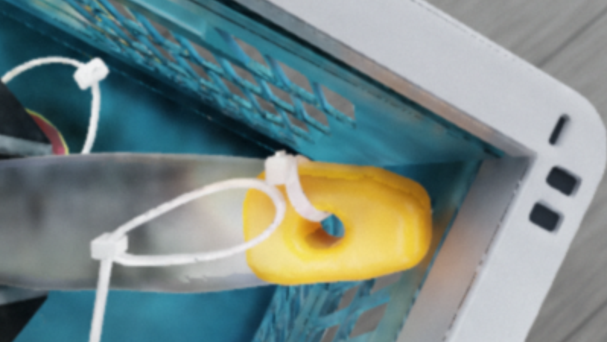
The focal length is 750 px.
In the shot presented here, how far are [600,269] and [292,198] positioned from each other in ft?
0.584

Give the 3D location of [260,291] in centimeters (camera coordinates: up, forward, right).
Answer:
(-3.8, 23.5, -1.3)

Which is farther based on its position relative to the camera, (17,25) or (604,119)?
(604,119)

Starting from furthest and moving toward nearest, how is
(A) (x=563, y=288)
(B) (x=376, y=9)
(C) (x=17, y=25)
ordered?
(A) (x=563, y=288)
(C) (x=17, y=25)
(B) (x=376, y=9)

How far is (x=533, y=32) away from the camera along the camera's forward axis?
25.2 centimetres

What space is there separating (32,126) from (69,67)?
0.074 metres

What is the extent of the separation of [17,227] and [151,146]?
0.095 m

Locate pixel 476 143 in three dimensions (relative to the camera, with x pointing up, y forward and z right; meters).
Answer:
(0.004, 0.105, 0.024)

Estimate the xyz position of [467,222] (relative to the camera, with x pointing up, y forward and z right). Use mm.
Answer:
(-7, 106, 24)

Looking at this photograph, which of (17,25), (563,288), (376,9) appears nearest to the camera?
(376,9)

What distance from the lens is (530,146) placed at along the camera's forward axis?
0.306ft

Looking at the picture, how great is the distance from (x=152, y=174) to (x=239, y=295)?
0.377 feet

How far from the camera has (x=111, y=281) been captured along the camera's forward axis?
5.14 inches

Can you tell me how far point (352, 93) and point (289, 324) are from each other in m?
0.090

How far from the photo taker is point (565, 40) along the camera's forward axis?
0.254 metres

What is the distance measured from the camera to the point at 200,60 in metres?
0.168

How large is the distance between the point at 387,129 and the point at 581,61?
0.502 feet

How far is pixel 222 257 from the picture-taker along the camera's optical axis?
0.120 m

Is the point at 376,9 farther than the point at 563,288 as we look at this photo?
No

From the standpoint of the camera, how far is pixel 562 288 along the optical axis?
0.830 ft

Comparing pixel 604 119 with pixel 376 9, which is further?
pixel 604 119

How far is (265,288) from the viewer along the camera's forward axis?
236 millimetres

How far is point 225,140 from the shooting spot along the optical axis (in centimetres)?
23.4
